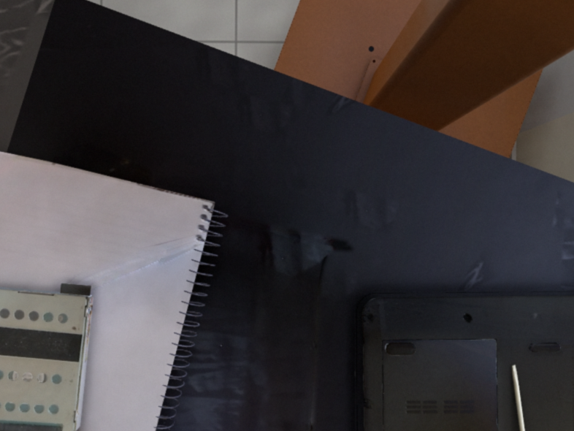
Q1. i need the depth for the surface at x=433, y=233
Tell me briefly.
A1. The surface at x=433, y=233 lies at roughly 306 mm from the camera.

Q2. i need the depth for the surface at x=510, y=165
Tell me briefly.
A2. The surface at x=510, y=165 lies at roughly 311 mm from the camera.

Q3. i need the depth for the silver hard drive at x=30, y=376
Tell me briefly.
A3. The silver hard drive at x=30, y=376 lies at roughly 242 mm from the camera.

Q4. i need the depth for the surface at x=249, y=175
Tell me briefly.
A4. The surface at x=249, y=175 lies at roughly 300 mm from the camera.

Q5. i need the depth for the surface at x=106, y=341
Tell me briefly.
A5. The surface at x=106, y=341 lies at roughly 259 mm from the camera.

